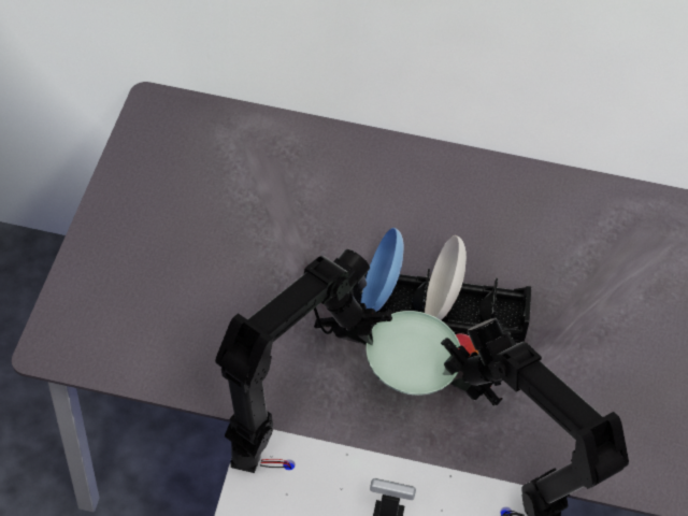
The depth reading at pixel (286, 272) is 3.09 m.
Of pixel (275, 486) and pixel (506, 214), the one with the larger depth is pixel (506, 214).
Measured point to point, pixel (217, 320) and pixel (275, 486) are 0.43 m apart.
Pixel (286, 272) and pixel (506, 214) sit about 0.56 m from each other.
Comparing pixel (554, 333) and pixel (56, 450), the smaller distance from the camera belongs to pixel (554, 333).
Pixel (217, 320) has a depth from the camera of 3.00 m.
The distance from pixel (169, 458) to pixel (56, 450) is 0.30 m.
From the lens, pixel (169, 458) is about 3.64 m away.
